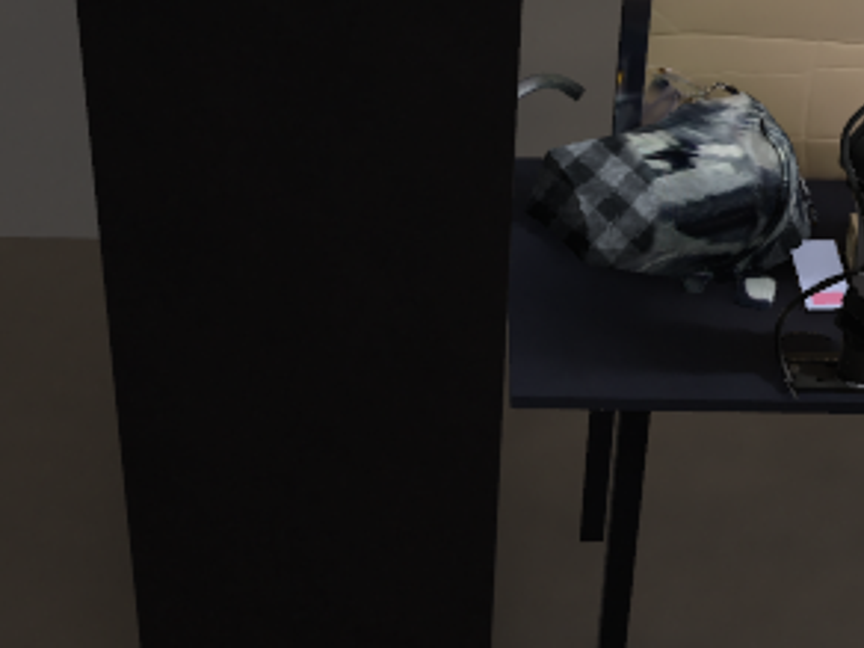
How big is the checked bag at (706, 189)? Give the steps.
Actual size ≈ 35.7 cm
Endpoints: (567, 245), (795, 155)
Size in the image = sqrt((795 - 567)^2 + (245 - 155)^2) = 245 px
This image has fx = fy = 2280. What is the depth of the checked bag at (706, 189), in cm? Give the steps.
Distance = focal length * actual size / size in the image = 2280 * 35.7 / 245 = 332.2 cm
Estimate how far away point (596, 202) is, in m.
3.201
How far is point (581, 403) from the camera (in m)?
3.020
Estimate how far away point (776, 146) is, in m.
3.119
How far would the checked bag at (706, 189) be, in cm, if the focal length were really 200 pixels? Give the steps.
Distance = focal length * actual size / size in the image = 200 * 35.7 / 245 = 29.1 cm
